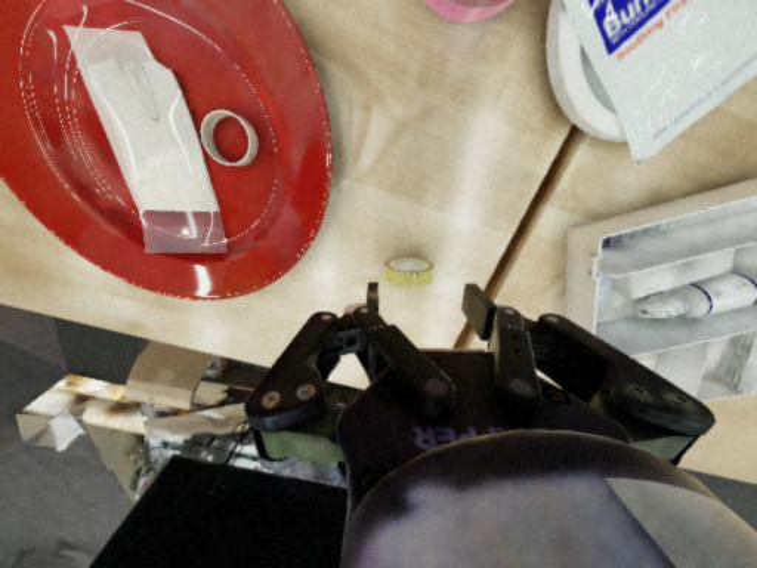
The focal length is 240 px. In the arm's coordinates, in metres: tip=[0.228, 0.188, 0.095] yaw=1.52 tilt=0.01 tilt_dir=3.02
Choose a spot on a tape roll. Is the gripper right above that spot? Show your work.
Tape roll: pixel (407, 272)
Spot straight below the gripper: (413, 278)
Offset right in the picture ≈ -0.005 m
Offset up in the picture ≈ 0.005 m
Picture right, in the arm's axes = (cos(yaw), sin(yaw)) = (cos(1.52), sin(1.52)) = (0.051, 0.999)
Picture up, in the arm's axes = (-sin(yaw), cos(yaw)) = (-0.999, 0.051)
Move = offset right * picture right + offset up * picture up = -0.005 * (0.051, 0.999) + 0.005 * (-0.999, 0.051) = (-0.005, -0.005) m
Target = tip + move = (0.228, 0.188) + (-0.005, -0.005) = (0.223, 0.183) m
Length of the move = sqrt((-0.005)^2 + (-0.005)^2) = 0.007 m
Lined up (within 0.02 m)? 0.007 < 0.02, so yes
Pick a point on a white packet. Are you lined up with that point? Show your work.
White packet: pixel (132, 96)
Spot straight below the gripper: (413, 278)
Offset right in the picture ≈ -0.206 m
Offset up in the picture ≈ 0.127 m
Picture right, in the arm's axes = (cos(yaw), sin(yaw)) = (cos(1.52), sin(1.52)) = (0.051, 0.999)
Picture up, in the arm's axes = (-sin(yaw), cos(yaw)) = (-0.999, 0.051)
Move = offset right * picture right + offset up * picture up = -0.206 * (0.051, 0.999) + 0.127 * (-0.999, 0.051) = (-0.137, -0.199) m
Target = tip + move = (0.228, 0.188) + (-0.137, -0.199) = (0.091, -0.011) m
Length of the move = sqrt((-0.137)^2 + (-0.199)^2) = 0.242 m
Lined up (within 0.02 m)? 0.242 >= 0.02, so no
